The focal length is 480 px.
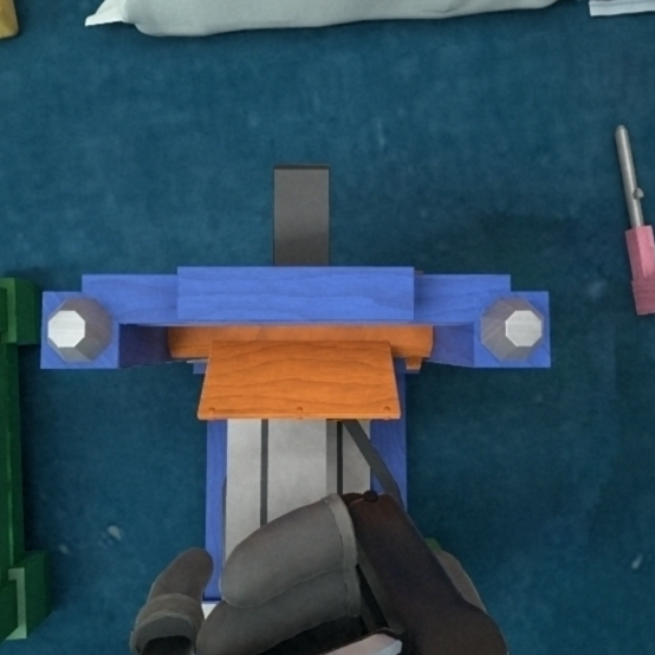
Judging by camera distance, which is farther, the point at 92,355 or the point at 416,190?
the point at 416,190

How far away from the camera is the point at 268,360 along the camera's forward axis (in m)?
0.15

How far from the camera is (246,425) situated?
198mm

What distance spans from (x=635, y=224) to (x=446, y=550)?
277 mm

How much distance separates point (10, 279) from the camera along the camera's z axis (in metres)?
0.32

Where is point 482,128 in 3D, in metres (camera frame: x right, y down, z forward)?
(0.119, -0.153, 0.366)

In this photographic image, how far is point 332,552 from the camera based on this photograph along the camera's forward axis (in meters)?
0.13

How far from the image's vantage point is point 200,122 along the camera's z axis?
359 mm

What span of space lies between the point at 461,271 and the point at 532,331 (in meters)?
0.25

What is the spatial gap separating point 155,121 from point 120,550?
12.47 inches

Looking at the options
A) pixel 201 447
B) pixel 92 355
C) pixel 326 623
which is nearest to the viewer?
pixel 92 355

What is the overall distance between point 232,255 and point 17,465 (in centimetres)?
20.5

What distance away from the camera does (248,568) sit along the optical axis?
120mm

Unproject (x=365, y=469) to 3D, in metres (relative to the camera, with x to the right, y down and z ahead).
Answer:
(0.019, 0.072, 0.244)

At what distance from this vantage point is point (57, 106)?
1.167 feet

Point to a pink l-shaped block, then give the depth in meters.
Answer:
[646,293], 0.348 meters

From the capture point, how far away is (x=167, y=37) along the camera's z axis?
362mm

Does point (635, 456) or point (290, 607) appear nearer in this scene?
point (290, 607)
